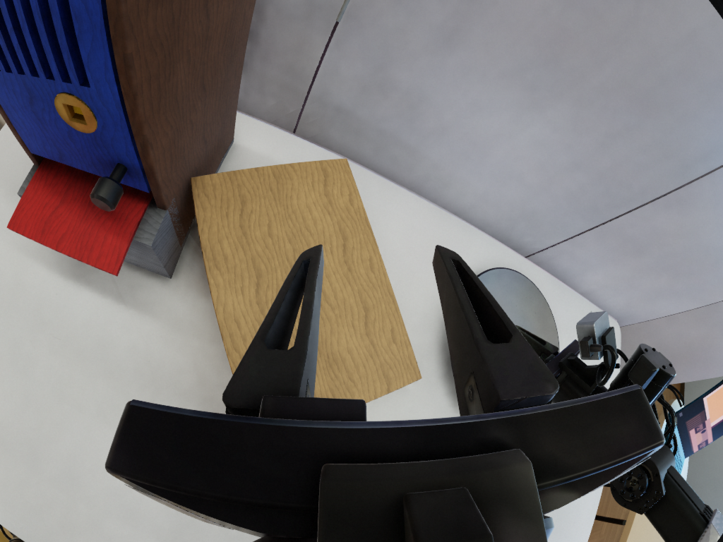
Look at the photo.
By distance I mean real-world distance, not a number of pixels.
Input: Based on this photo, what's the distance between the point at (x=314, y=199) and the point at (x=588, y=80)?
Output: 276 millimetres.
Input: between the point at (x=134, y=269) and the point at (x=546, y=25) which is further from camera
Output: The point at (x=134, y=269).
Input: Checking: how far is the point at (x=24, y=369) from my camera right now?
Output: 196 millimetres.
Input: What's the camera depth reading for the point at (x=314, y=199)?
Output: 284 millimetres.
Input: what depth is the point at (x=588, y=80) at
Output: 208 millimetres.
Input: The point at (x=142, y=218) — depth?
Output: 207 millimetres.
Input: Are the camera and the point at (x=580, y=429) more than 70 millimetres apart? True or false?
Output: False.
